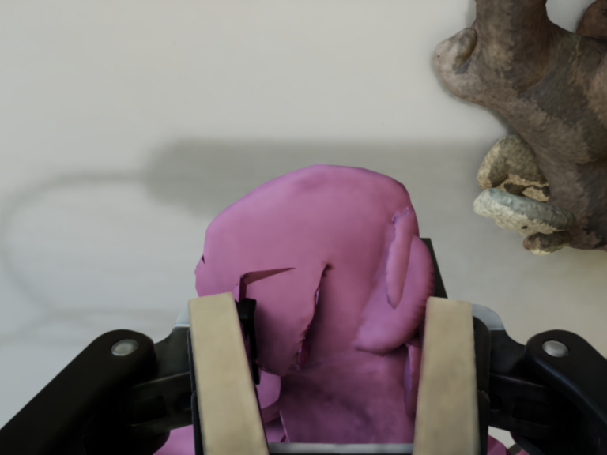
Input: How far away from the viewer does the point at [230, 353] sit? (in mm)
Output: ~112 mm
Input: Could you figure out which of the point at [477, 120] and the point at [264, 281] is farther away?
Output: The point at [477, 120]
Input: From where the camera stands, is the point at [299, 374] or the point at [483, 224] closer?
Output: The point at [299, 374]
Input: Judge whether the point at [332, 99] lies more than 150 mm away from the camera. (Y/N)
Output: Y
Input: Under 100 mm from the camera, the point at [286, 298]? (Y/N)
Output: N
